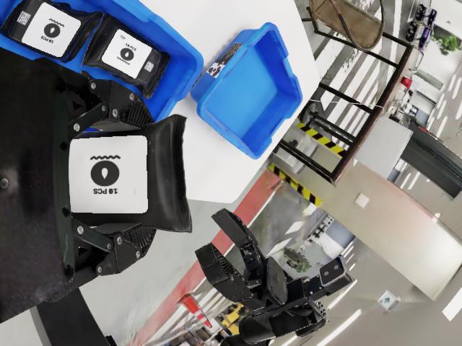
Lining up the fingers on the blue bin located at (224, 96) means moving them 1.4 cm right and 17.5 cm up.
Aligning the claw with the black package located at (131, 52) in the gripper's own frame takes 8.4 cm left and 17.3 cm up.
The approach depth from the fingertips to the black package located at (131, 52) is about 7.8 cm.
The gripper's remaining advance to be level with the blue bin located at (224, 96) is 33.2 cm.
